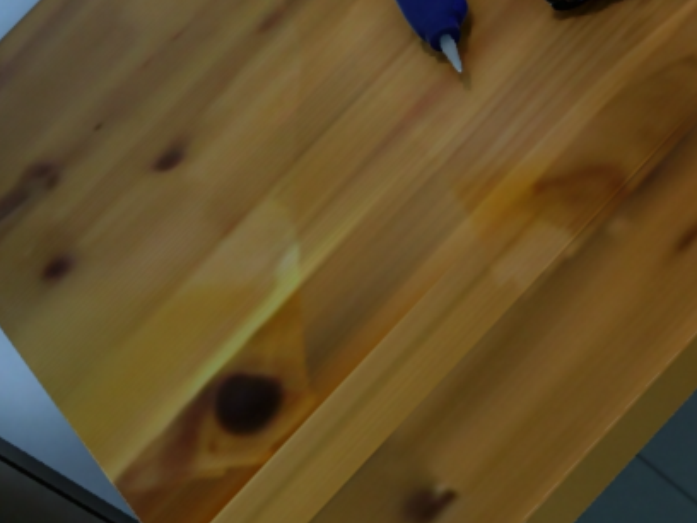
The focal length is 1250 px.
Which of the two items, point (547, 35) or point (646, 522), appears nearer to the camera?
point (547, 35)

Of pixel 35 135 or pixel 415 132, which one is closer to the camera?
pixel 415 132

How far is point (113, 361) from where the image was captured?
58.7cm

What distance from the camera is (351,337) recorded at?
52.6 cm

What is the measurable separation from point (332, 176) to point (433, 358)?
0.12 metres

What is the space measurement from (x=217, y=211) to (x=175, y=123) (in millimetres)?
75

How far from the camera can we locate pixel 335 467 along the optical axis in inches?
19.53

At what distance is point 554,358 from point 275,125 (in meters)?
0.21

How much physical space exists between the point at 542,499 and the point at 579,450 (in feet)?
0.07

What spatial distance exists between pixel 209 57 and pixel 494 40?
17.2cm

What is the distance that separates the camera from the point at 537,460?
17.93 inches

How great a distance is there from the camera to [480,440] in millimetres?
471

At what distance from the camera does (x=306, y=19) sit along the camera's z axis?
2.127 feet

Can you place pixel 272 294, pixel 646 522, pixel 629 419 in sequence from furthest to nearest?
pixel 646 522 > pixel 272 294 > pixel 629 419

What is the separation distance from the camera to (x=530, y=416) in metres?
0.47

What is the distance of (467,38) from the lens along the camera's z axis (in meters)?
0.58

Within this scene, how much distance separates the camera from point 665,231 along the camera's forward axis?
0.48 metres

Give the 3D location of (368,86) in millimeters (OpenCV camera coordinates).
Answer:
(9, -84, 600)

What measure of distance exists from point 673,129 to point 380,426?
16.8 centimetres

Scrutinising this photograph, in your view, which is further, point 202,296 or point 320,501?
point 202,296

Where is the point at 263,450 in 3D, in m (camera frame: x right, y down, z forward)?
(-0.035, 0.078, 0.517)

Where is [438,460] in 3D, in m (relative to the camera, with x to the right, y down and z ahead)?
(0.034, 0.076, 0.475)

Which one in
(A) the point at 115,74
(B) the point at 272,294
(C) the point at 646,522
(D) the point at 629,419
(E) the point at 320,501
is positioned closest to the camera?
(D) the point at 629,419
